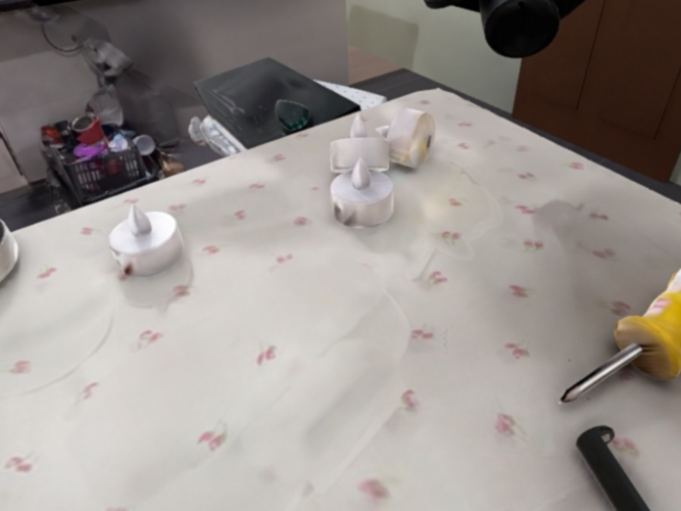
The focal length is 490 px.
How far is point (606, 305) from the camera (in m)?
0.226
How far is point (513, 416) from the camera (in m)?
0.187
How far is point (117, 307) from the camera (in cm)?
24.9
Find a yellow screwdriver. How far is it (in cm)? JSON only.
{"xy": [663, 350], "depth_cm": 18.2}
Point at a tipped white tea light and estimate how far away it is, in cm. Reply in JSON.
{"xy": [416, 144], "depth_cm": 31.8}
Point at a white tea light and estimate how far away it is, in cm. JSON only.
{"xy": [153, 250], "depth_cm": 25.9}
